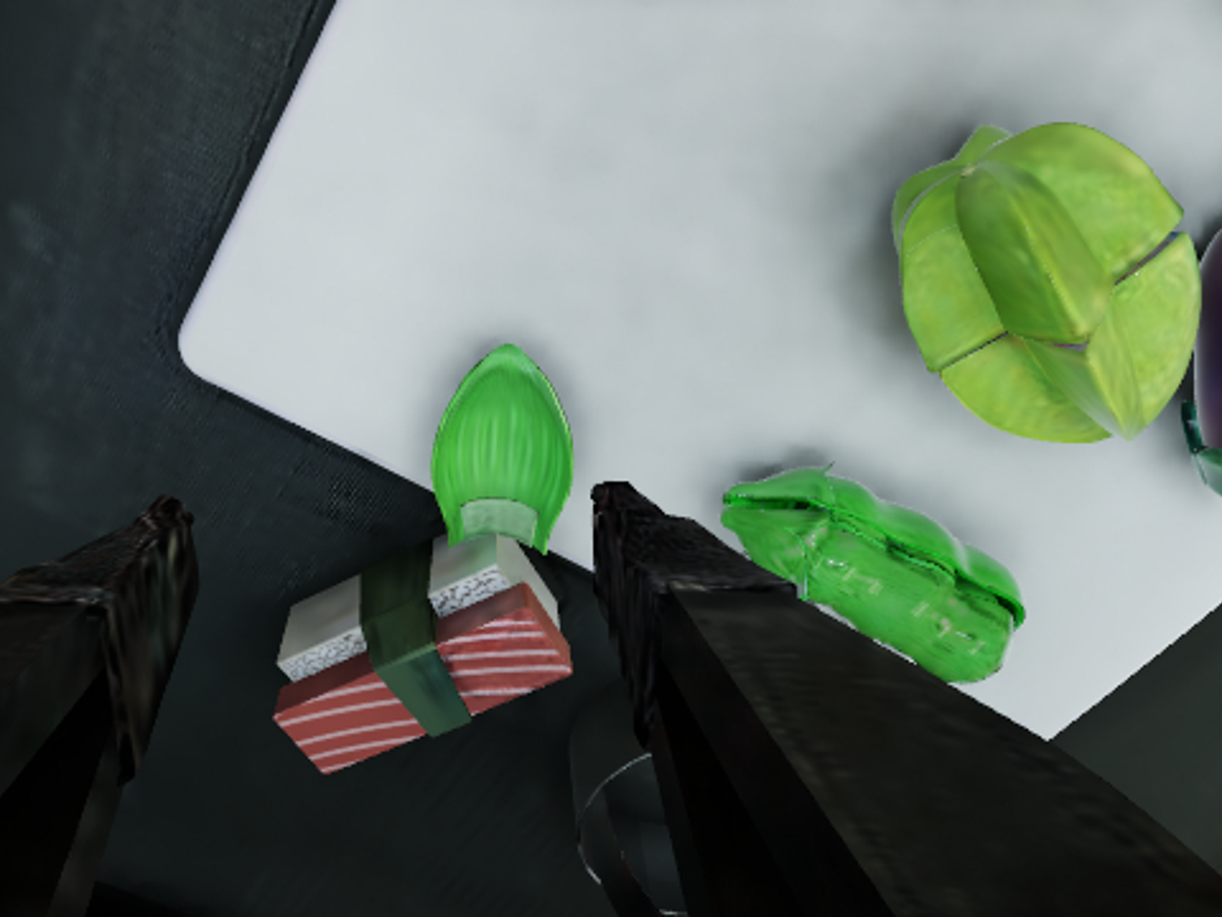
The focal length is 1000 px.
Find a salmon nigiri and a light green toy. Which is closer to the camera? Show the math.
Salmon nigiri: at (484, 625), depth ~ 24.1 cm
Light green toy: at (1055, 199), depth ~ 18.1 cm
Depths: 18.1 < 24.1
Closer to the camera: light green toy
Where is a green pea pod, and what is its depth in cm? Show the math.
Position in the image: (803, 495)
Endpoints: (768, 478), (1020, 588)
Apparent size = sqrt((1020 - 768)**2 + (588 - 478)**2) = 275 px
Actual size ~ 6.9 cm
Depth = focal length * actual size / apparent size = 1000 * 6.9 / 275 = 25.1 cm
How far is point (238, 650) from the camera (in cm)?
29.4
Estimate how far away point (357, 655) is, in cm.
25.8
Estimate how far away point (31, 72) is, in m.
0.213
